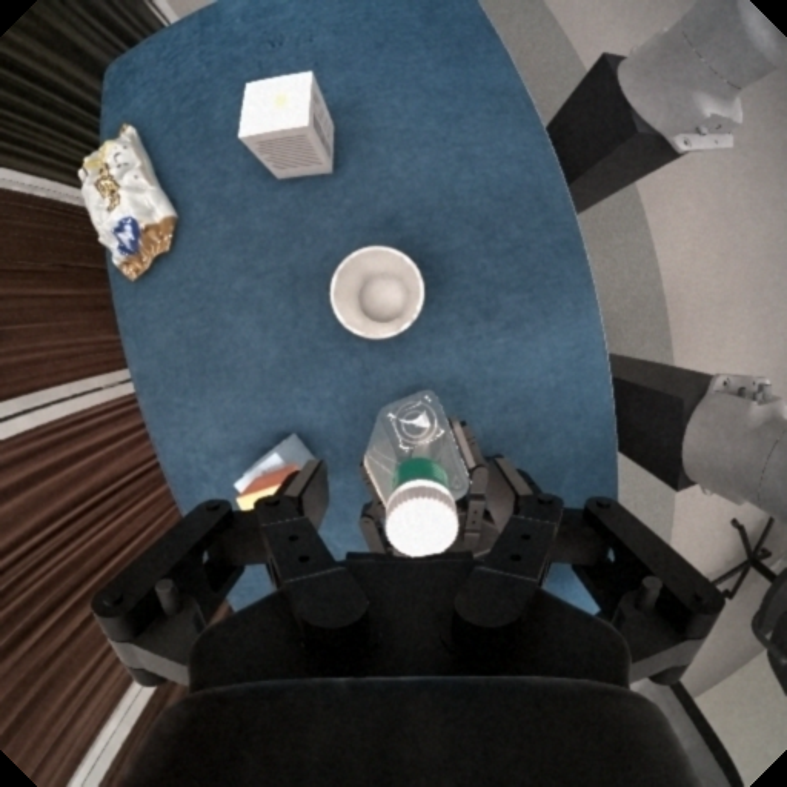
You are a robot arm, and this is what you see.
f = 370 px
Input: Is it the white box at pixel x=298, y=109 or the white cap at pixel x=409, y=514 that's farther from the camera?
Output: the white box
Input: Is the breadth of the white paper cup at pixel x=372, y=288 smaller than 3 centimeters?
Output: no
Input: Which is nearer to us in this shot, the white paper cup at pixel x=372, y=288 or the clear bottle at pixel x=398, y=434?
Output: the clear bottle
